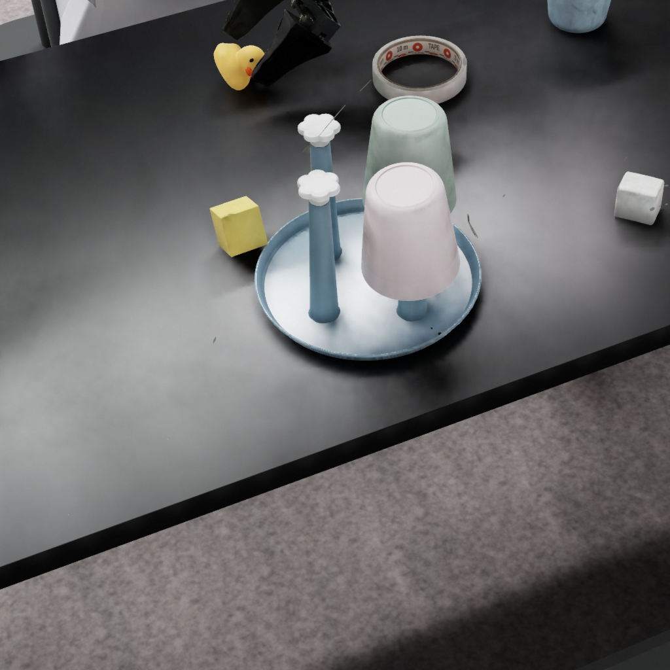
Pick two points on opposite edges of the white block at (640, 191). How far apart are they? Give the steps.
Actual size: about 3.9 cm
Edges: (633, 221), (644, 175)
Apparent size = sqrt((644 - 633)^2 + (221 - 175)^2) = 47 px
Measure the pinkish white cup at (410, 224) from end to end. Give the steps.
Actual size: about 10.3 cm
Edges: (410, 162), (410, 300)
Apparent size = 300 - 162 = 138 px
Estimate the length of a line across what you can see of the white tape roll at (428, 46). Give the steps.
Actual size: about 8.9 cm
Edges: (372, 65), (466, 72)
Apparent size = sqrt((466 - 372)^2 + (72 - 65)^2) = 94 px
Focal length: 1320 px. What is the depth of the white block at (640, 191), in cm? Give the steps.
Depth = focal length * actual size / apparent size = 1320 * 3.9 / 47 = 109.5 cm
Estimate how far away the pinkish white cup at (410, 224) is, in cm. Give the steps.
Depth = focal length * actual size / apparent size = 1320 * 10.3 / 138 = 98.5 cm
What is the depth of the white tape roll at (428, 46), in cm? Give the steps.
Depth = focal length * actual size / apparent size = 1320 * 8.9 / 94 = 125.0 cm
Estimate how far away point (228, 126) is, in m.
1.225
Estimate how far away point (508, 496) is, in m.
1.712
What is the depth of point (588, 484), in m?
1.719
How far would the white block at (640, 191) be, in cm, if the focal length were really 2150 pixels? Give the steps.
Depth = focal length * actual size / apparent size = 2150 * 3.9 / 47 = 178.4 cm
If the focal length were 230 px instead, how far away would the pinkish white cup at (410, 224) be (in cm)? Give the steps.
Depth = focal length * actual size / apparent size = 230 * 10.3 / 138 = 17.2 cm
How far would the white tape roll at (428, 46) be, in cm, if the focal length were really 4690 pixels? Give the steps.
Depth = focal length * actual size / apparent size = 4690 * 8.9 / 94 = 444.1 cm
